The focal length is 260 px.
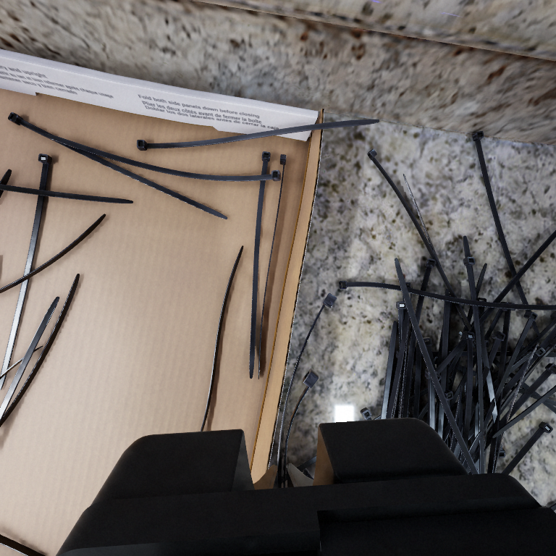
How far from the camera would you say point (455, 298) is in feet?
0.732

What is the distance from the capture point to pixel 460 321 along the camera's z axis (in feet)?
0.794

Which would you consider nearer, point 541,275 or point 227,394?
point 227,394

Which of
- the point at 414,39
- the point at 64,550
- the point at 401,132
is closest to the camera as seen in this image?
the point at 64,550

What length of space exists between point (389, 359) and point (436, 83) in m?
0.225

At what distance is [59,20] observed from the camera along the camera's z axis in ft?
0.575

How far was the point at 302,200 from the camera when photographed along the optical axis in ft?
0.739

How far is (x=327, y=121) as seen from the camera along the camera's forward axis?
0.240 metres

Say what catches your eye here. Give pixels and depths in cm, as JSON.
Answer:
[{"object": "zip tie", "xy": [212, 376], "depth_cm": 21.8}]

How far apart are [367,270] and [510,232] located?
0.485 ft

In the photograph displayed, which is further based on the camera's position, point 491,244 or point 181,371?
point 491,244

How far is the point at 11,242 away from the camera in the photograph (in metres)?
0.216

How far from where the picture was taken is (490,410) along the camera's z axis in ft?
0.723

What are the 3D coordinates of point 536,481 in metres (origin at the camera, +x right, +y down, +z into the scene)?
(0.244, 0.192, 0.242)

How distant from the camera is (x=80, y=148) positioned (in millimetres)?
215

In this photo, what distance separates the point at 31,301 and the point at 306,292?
234mm

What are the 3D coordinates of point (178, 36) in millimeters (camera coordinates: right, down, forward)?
(-69, -168, 178)

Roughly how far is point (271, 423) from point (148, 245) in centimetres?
17.7
